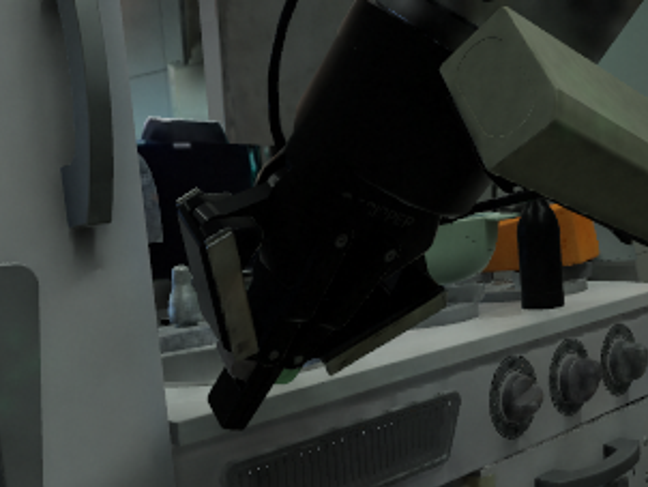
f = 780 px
Prompt: The black bottle @ (539, 228) from the oven knob @ (518, 389), distance? Use centimeters.
Response: Just about 14.2 centimetres.

Prompt: The oven knob @ (518, 389): how wide? Use centimeters.
Response: 2.6 centimetres or so.

Prompt: depth of the oven knob @ (518, 389)
Use centimeters.
Response: 53.6 centimetres, roughly.

Prompt: depth of the black bottle @ (539, 228)
Use centimeters.
Response: Depth: 60.0 centimetres.

